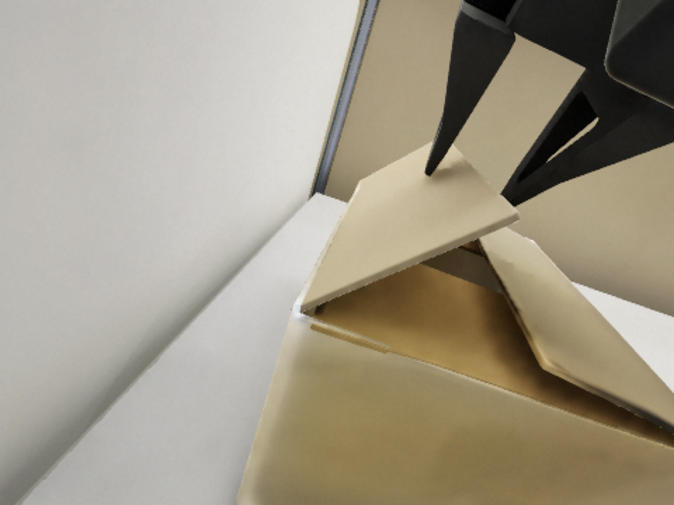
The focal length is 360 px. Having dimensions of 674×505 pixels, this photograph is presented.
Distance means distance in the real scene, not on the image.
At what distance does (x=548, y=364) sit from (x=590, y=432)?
0.03 metres

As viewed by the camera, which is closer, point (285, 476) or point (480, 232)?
point (480, 232)

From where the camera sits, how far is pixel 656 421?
0.11 m

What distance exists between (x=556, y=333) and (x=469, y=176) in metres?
0.07

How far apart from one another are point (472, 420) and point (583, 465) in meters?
0.04

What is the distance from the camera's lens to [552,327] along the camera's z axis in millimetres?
139

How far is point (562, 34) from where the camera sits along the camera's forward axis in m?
0.11

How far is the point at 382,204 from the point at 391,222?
4.0cm

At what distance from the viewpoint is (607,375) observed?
0.398 feet

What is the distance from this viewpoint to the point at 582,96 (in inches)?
6.27

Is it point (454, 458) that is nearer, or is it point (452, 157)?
point (454, 458)

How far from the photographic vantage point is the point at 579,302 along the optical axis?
19.2cm

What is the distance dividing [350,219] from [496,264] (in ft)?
0.27

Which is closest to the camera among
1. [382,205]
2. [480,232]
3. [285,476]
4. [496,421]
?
[480,232]

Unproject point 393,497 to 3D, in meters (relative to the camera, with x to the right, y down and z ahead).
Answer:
(0.024, 0.100, 0.144)

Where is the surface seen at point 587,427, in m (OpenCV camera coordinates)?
(0.084, 0.058, 0.115)

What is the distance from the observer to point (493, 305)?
168mm

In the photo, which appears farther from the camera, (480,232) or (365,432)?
(365,432)

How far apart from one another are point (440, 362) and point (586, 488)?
0.247ft

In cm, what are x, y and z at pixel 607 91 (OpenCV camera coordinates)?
(10.8, -6.4, 13.7)

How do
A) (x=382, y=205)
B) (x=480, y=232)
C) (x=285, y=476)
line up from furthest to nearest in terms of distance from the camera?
(x=382, y=205)
(x=285, y=476)
(x=480, y=232)

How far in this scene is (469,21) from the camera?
0.371 feet

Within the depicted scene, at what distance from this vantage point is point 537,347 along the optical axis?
117mm
